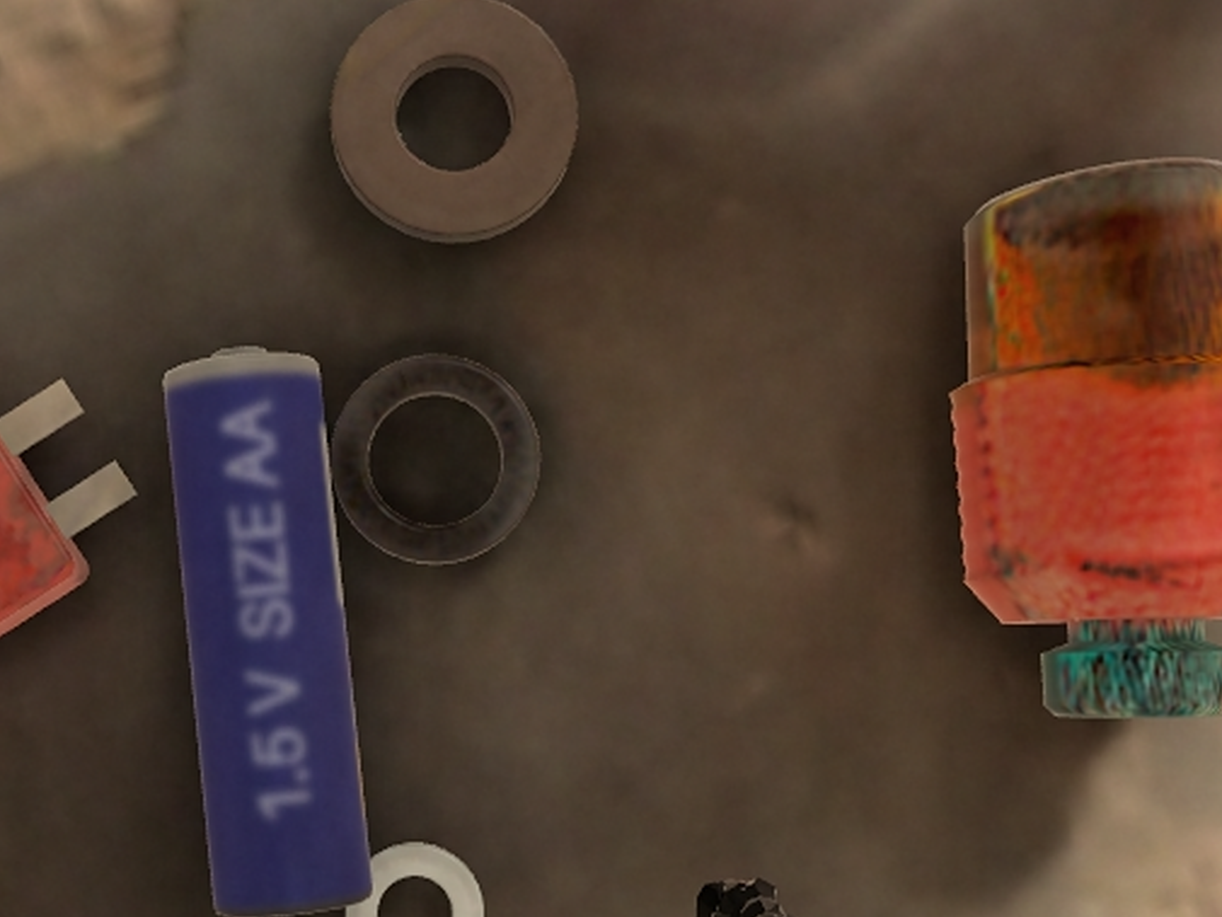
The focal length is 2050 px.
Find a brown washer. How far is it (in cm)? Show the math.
Pixel: (504, 59)
Endpoints: (331, 117), (577, 117)
Size in pixels = 577 - 331 = 246 px
Physical size: about 2.4 cm
Depth = focal length * physical size / size in pixels = 2050 * 2.4 / 246 = 20.0 cm
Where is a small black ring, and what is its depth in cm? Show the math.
Pixel: (439, 543)
Endpoints: (331, 459), (539, 459)
Size in pixels = 539 - 331 = 208 px
Physical size: about 2.0 cm
Depth = focal length * physical size / size in pixels = 2050 * 2.0 / 208 = 19.7 cm
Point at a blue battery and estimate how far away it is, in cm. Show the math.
Pixel: (218, 446)
Endpoints: (236, 348), (295, 914)
Size in pixels = sqrt((295 - 236)^2 + (914 - 348)^2) = 569 px
Physical size: about 5.2 cm
Depth = focal length * physical size / size in pixels = 2050 * 5.2 / 569 = 18.7 cm
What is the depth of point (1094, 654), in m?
0.182
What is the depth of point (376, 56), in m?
0.202
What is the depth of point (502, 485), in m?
0.199
